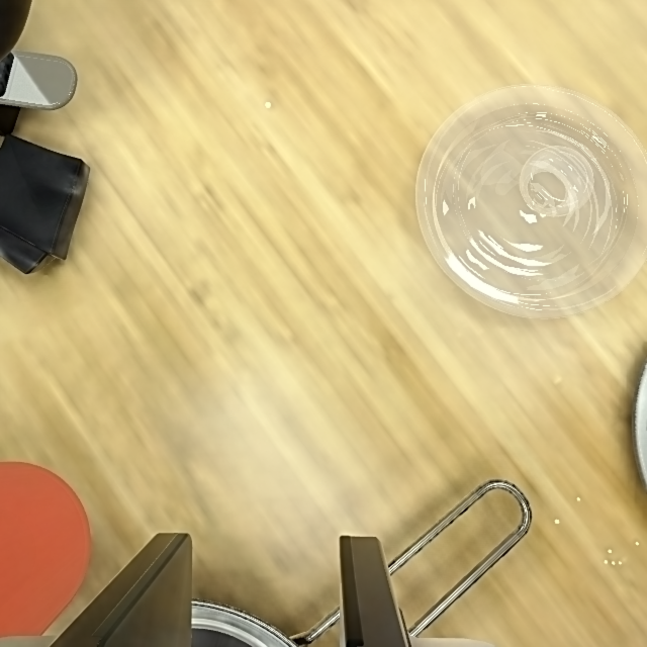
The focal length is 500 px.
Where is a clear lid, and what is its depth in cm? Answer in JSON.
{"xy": [536, 155], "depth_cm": 17.4}
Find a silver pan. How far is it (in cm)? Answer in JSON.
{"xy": [426, 539], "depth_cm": 16.4}
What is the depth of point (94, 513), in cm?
18.4
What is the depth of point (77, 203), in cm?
19.6
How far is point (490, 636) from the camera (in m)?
0.180
